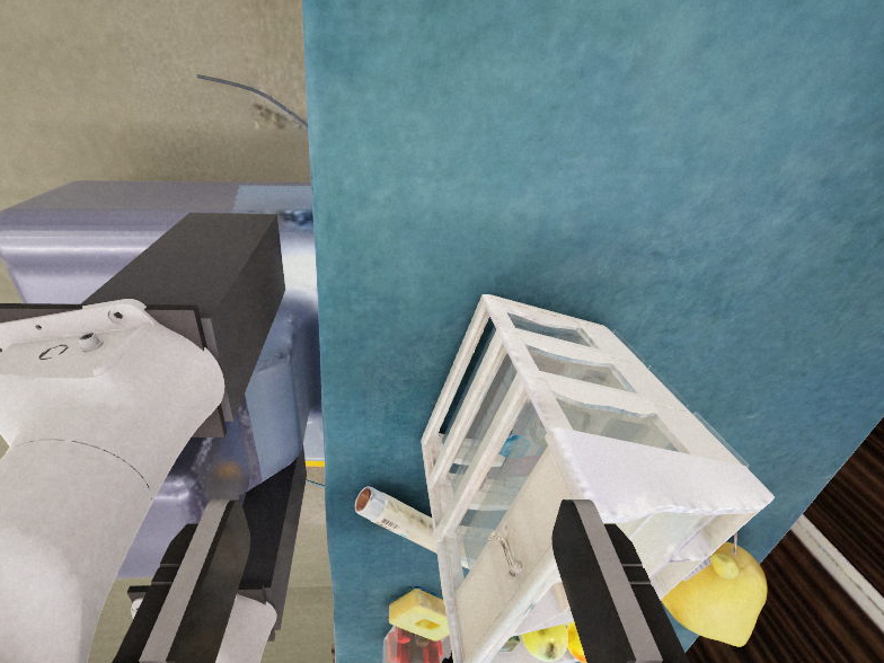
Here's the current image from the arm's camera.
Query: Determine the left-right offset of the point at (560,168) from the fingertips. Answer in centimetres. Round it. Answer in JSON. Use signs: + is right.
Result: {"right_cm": 14}
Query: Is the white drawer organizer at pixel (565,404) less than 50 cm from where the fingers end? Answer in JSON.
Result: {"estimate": true}
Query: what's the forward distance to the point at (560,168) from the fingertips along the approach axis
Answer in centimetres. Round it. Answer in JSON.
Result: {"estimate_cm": 31}
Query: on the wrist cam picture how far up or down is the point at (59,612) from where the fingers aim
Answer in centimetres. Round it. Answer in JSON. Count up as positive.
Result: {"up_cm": -17}
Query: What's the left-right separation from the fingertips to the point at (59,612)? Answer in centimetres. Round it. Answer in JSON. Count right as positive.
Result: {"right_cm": -20}
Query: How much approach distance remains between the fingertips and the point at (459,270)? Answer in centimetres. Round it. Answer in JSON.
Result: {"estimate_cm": 30}
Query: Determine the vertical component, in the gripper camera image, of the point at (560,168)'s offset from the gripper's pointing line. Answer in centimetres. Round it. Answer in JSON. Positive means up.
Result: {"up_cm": 3}
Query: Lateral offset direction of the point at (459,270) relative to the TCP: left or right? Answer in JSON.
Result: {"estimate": "right"}
